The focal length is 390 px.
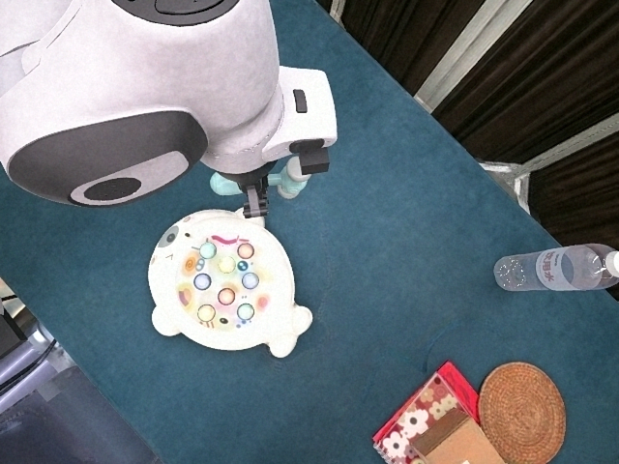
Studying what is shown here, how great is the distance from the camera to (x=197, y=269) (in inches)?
22.00

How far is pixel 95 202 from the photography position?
241 millimetres

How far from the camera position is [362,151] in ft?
2.23

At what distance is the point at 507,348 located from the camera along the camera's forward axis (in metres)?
0.65

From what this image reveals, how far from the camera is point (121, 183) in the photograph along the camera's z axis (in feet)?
0.75

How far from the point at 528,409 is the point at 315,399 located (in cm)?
34.5

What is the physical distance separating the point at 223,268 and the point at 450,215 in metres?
0.40

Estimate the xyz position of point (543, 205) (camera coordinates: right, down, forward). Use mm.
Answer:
(817, -93, 1352)

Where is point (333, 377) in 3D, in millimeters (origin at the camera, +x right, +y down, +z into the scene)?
(37, 227, 602)

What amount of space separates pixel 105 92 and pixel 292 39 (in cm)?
59.0

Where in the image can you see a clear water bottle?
(566, 263)

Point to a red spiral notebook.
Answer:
[414,414]

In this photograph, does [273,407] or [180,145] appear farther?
[273,407]

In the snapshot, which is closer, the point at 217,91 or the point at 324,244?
the point at 217,91

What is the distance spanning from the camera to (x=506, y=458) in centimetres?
60.0

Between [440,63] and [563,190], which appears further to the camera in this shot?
[563,190]

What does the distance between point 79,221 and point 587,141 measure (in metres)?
1.32

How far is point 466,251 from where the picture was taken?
2.193 ft

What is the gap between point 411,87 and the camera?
111.6cm
